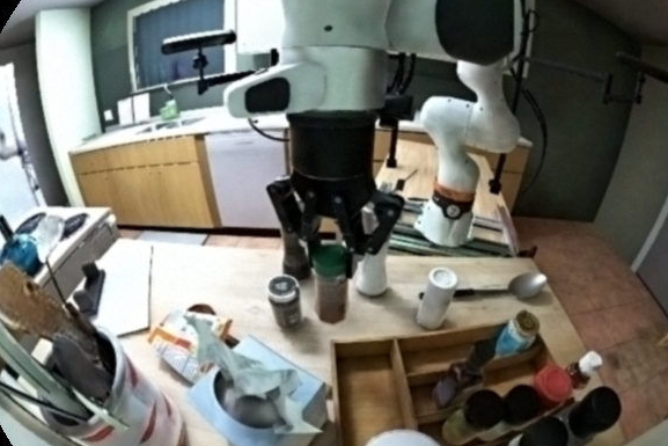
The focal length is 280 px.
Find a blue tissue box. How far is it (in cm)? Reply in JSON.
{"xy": [244, 430], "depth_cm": 20.3}
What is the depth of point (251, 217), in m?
2.067
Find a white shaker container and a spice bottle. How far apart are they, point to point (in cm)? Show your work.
White shaker container: pixel (433, 313), depth: about 44.4 cm
Spice bottle: pixel (331, 291), depth: about 30.8 cm
Gap in the image plane: about 17.5 cm
Depth gap = 44.4 - 30.8 = 13.6 cm
Distance = sqrt(gap in the image plane^2 + depth gap^2) = sqrt(17.5^2 + 13.6^2) = 22.2 cm
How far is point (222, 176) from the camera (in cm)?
187.2
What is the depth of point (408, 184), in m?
1.176
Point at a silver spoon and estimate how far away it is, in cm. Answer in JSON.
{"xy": [536, 280], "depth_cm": 54.0}
